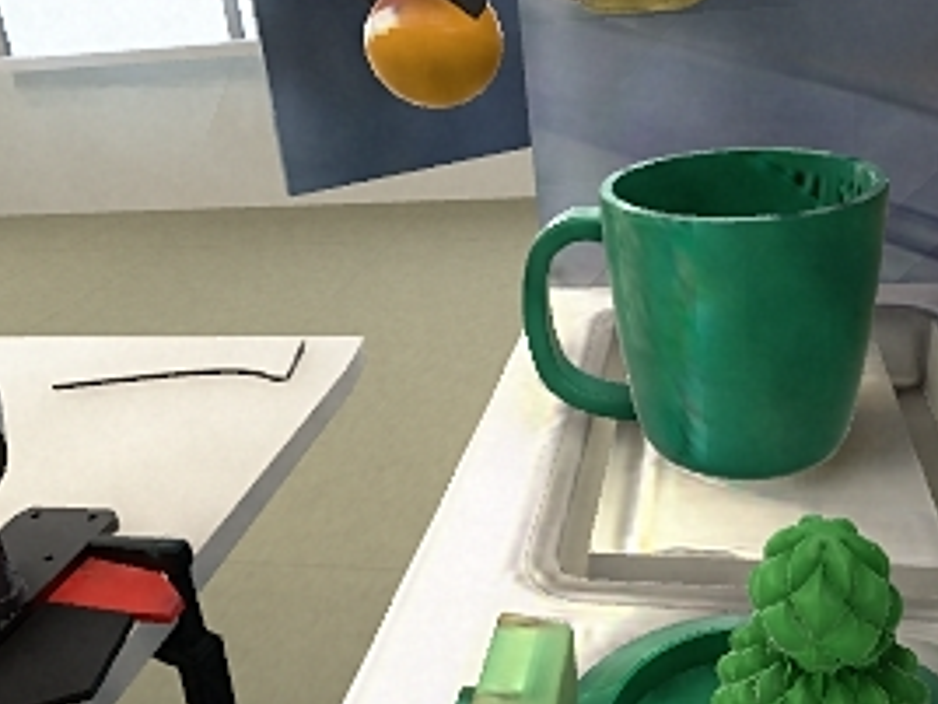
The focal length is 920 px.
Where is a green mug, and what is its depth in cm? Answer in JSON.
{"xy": [789, 271], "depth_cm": 27.9}
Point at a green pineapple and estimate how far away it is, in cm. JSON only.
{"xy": [806, 702], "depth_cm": 16.3}
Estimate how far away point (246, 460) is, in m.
0.663
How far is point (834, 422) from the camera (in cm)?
31.4
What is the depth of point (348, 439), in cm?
221.1
